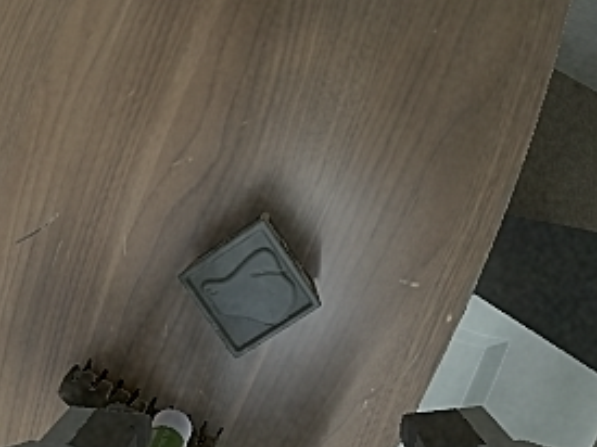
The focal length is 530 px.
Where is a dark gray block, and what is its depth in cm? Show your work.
Location: (259, 307)
Edges: (206, 316), (297, 256)
Span in the image = sqrt((297 - 206)**2 + (316 - 256)**2) = 109 px
Real span ~ 5.8 cm
Depth = focal length * real span / span in the image = 530 * 5.8 / 109 = 28.2 cm
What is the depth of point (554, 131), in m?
1.16
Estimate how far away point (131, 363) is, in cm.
31.6
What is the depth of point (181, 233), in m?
0.31
